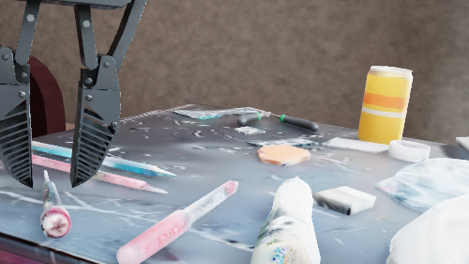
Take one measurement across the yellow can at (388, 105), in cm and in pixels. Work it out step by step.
Physical size ≈ 5.3 cm
Edge pixels: (363, 101), (406, 108)
Size in the image = √((406 - 363)² + (108 - 101)²) = 44 px
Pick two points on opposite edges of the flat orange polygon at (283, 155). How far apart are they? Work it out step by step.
Physical size ≈ 5.6 cm
Edge pixels: (257, 155), (310, 155)
Size in the image = 310 - 257 = 53 px
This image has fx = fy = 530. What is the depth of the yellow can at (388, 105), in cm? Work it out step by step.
Distance from the camera = focal length · physical size / size in the image = 530 · 5.3 / 44 = 63.8 cm
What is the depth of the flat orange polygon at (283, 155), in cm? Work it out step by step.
Distance from the camera = focal length · physical size / size in the image = 530 · 5.6 / 53 = 56.0 cm
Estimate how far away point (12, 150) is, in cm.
30.3
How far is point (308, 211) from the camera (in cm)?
31.0
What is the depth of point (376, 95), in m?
0.650
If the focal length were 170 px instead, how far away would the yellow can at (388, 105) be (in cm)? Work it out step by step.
Distance from the camera = focal length · physical size / size in the image = 170 · 5.3 / 44 = 20.5 cm
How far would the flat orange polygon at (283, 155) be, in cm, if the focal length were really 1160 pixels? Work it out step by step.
Distance from the camera = focal length · physical size / size in the image = 1160 · 5.6 / 53 = 122.6 cm
